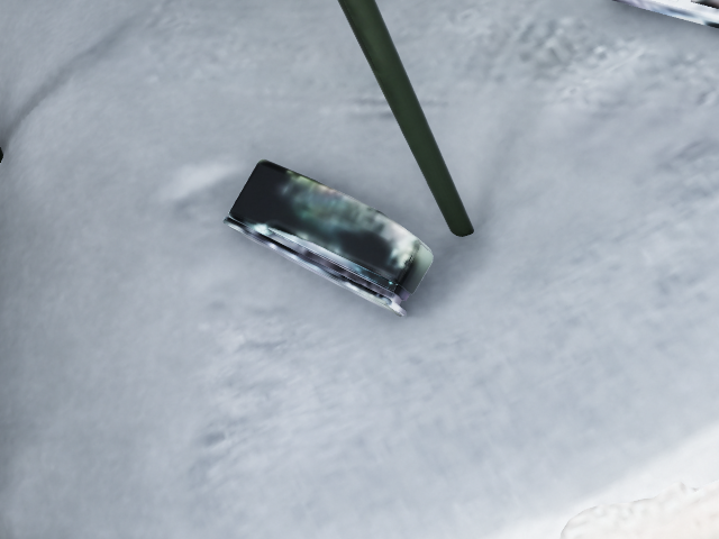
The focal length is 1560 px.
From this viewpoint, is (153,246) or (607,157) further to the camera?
(153,246)

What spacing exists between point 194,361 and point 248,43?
295mm

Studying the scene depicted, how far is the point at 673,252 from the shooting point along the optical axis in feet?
3.407

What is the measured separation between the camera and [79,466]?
1.134 m

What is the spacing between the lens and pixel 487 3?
1230 mm

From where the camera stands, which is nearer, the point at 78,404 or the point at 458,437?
the point at 458,437

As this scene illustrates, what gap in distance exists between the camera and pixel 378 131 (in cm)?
119.8

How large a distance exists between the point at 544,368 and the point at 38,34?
623 millimetres

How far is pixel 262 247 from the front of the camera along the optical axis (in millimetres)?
1162

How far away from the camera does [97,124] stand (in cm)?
127.7

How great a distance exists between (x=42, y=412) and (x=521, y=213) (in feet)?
1.277

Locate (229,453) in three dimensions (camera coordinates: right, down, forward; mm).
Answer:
(-89, 126, 1073)

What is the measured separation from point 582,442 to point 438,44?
0.366 m

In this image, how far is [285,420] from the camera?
3.510 ft

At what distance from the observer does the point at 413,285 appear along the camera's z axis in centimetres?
109.7

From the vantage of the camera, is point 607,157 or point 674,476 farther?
point 607,157

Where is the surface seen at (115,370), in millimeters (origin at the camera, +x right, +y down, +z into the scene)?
(-182, 75, 1160)

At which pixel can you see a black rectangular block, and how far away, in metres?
[301, 236], 1.124 metres
